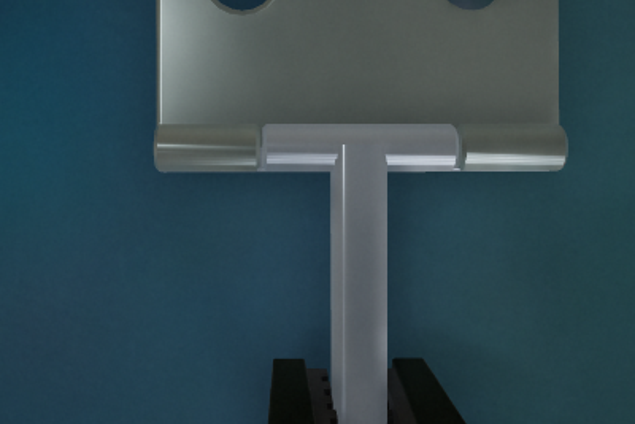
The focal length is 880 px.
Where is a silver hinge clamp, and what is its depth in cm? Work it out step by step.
Pixel: (224, 89)
Opposite edges: (157, 168), (559, 168)
Apparent span = 559 - 157 = 402 px
Real span ≈ 5.4 cm
Depth = focal length * real span / apparent span = 880 * 5.4 / 402 = 11.8 cm
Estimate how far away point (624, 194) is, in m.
0.151
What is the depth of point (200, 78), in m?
0.120
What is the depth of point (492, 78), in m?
0.120
